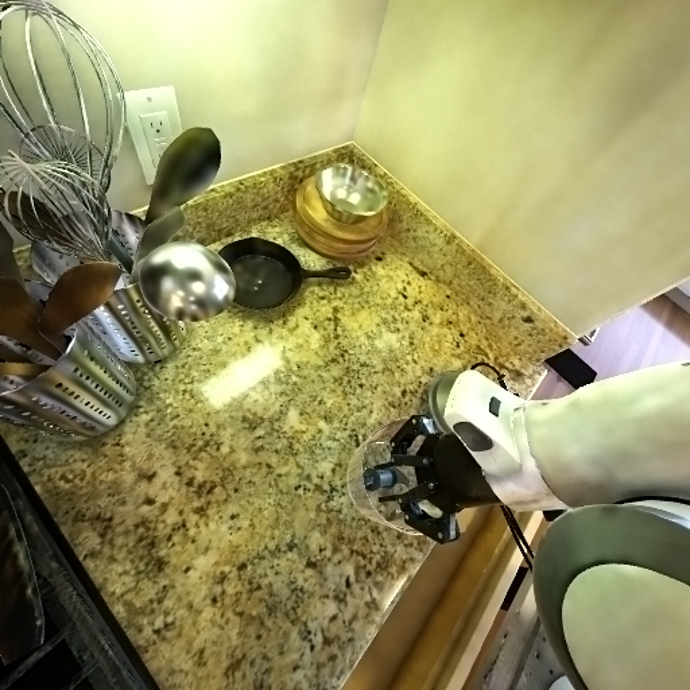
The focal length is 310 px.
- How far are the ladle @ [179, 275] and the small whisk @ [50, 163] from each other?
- They're about 12.1 centimetres apart.
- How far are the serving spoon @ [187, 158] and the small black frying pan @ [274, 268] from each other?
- They're about 28.8 centimetres apart.
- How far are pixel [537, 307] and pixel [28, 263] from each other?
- They're about 79.7 centimetres apart.
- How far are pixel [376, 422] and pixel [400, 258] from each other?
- They're about 39.0 centimetres apart.
